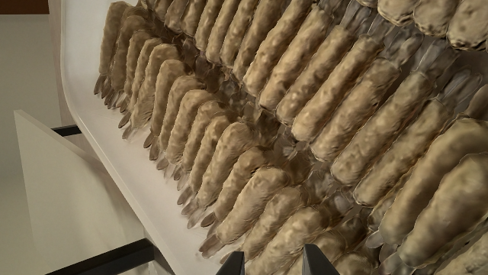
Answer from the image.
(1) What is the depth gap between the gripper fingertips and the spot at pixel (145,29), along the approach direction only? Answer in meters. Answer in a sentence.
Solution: Along the tool axis, the spot at pixel (145,29) sits beyond the tool tip by 0.273 m.
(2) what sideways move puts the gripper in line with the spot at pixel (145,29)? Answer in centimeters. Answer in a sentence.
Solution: Measured sideways from the fingers, the position of the spot at pixel (145,29) is 10.7 cm left.
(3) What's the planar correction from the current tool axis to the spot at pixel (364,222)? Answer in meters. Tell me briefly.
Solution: The gripper should go 0.054 m right and 0.071 m down.
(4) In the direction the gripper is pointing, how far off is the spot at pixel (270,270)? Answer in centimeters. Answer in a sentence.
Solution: Along the gripper's pointing direction, the spot at pixel (270,270) lies ahead of the fingertips by 11.7 cm.
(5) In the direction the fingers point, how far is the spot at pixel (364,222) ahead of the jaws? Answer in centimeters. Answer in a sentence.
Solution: Depth-wise, along the approach, the spot at pixel (364,222) lies in front of the fingers by 11.4 cm.
